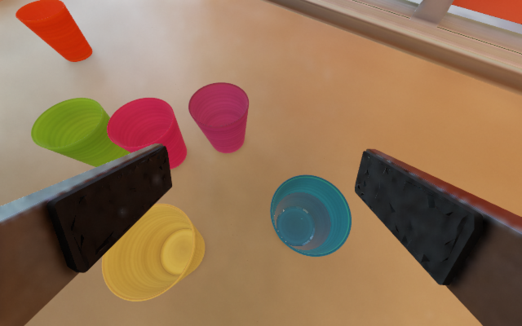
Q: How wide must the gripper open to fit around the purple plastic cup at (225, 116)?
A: 73 mm
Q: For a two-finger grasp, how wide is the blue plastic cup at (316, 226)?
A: 76 mm
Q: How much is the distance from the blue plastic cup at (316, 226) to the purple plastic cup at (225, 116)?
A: 209 mm
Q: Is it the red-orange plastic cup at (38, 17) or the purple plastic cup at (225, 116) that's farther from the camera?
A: The red-orange plastic cup
